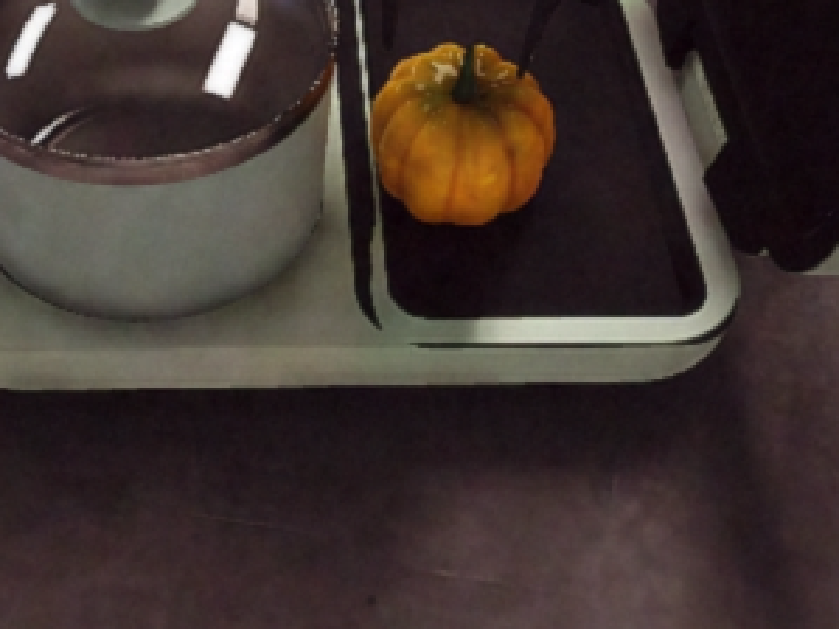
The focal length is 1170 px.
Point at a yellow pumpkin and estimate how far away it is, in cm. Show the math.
Pixel: (481, 141)
Edges: (370, 134), (554, 134)
Size in pixels = 554 - 370 = 184 px
Actual size ≈ 8.2 cm
Depth = focal length * actual size / size in pixels = 1170 * 8.2 / 184 = 52.1 cm
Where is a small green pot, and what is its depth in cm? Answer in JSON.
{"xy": [223, 220], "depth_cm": 44.7}
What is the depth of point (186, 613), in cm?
46.8
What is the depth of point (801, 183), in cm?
48.7
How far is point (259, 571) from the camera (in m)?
0.481
